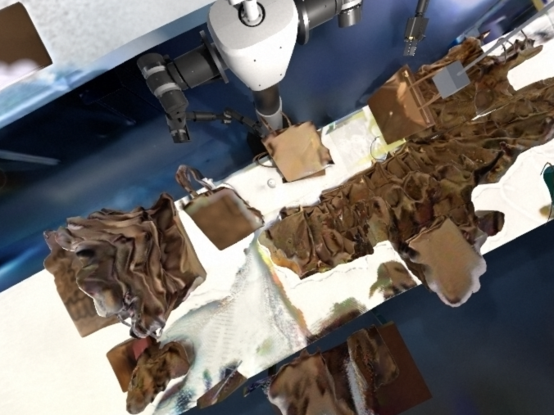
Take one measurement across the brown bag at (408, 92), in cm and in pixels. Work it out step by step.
Real span ≈ 36.6 cm
Edges: (398, 70), (426, 128)
Span in pixels = √((426 - 398)² + (128 - 70)²) = 64 px
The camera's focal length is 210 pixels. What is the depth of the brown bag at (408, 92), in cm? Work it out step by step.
Distance = focal length × real span / span in pixels = 210 × 36.6 / 64 = 120.1 cm
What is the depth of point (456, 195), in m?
1.221
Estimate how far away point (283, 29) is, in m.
0.699
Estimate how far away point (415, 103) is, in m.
1.182
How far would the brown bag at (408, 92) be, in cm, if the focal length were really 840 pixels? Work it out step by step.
Distance = focal length × real span / span in pixels = 840 × 36.6 / 64 = 480.4 cm
